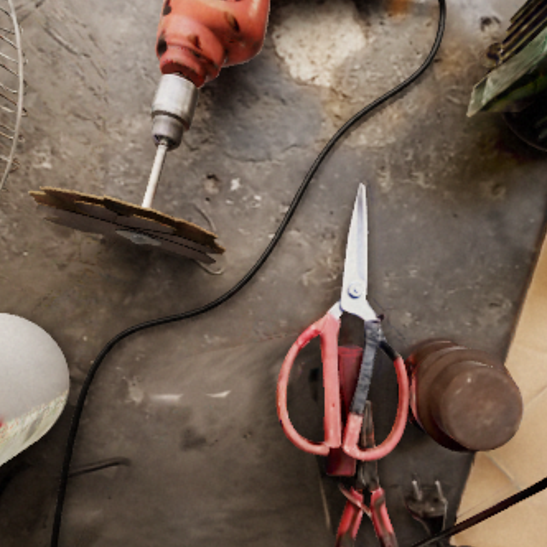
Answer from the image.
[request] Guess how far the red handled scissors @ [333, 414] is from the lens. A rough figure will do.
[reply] Approx. 32 cm
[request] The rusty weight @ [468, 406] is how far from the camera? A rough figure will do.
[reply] Approx. 30 cm
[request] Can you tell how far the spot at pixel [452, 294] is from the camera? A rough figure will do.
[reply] Approx. 37 cm
